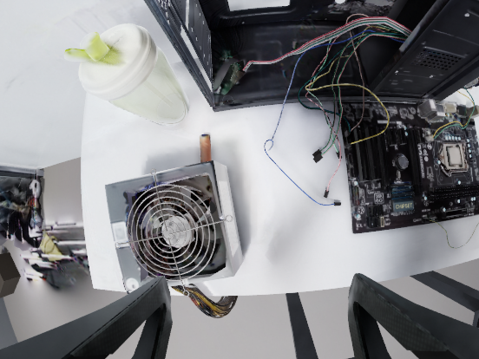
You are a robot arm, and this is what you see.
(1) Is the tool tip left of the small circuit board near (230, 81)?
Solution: no
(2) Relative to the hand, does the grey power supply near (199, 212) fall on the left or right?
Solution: left
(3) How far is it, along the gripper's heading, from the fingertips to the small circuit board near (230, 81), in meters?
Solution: about 0.324 m
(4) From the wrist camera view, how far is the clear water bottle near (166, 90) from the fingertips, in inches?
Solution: about 10.1 in
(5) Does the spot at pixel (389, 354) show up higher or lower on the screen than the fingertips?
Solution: lower
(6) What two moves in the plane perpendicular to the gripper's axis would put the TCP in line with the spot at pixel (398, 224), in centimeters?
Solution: right: 22.8 cm; down: 9.3 cm
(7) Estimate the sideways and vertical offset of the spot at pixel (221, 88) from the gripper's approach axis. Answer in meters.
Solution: left: 0.053 m; up: 0.097 m
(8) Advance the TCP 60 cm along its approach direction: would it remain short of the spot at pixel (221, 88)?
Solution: no
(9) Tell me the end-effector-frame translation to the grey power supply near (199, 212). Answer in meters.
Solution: left: 0.070 m; down: 0.057 m; forward: 0.193 m
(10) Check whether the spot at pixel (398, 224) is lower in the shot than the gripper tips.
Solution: no
